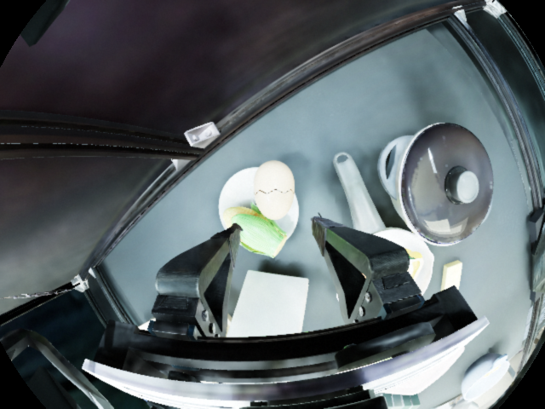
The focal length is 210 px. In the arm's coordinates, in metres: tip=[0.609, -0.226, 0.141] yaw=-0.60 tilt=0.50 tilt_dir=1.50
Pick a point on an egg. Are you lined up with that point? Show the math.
Egg: pixel (268, 204)
Where the gripper would land: (293, 205)
Gap right in the image: about -0.017 m
Gap up in the image: about 0.009 m
Image right, in the arm's axes = (cos(yaw), sin(yaw)) = (cos(-0.60), sin(-0.60)) = (0.825, -0.565)
Image up, in the arm's axes = (-sin(yaw), cos(yaw)) = (0.565, 0.825)
Move = gap right * image right + gap up * image up = -0.017 * (0.825, -0.565) + 0.009 * (0.565, 0.825) = (-0.009, 0.017) m
New position = tip + move = (0.609, -0.226) + (-0.009, 0.017) = (0.600, -0.209) m
Length of the move = sqrt((-0.009)^2 + 0.017^2) = 0.019 m
Lined up (within 0.02 m)? 0.019 < 0.02, so yes
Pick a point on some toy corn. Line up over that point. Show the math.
Toy corn: pixel (261, 238)
Where the gripper would land: (293, 205)
Gap right in the image: about -0.029 m
Gap up in the image: about -0.027 m
Image right, in the arm's axes = (cos(yaw), sin(yaw)) = (cos(-0.60), sin(-0.60)) = (0.825, -0.565)
Image up, in the arm's axes = (-sin(yaw), cos(yaw)) = (0.565, 0.825)
Move = gap right * image right + gap up * image up = -0.029 * (0.825, -0.565) + (-0.027) * (0.565, 0.825) = (-0.039, -0.006) m
New position = tip + move = (0.609, -0.226) + (-0.039, -0.006) = (0.570, -0.232) m
Length of the move = sqrt((-0.039)^2 + (-0.006)^2) = 0.039 m
Lined up already (within 0.02 m)? 0.039 >= 0.02, so no
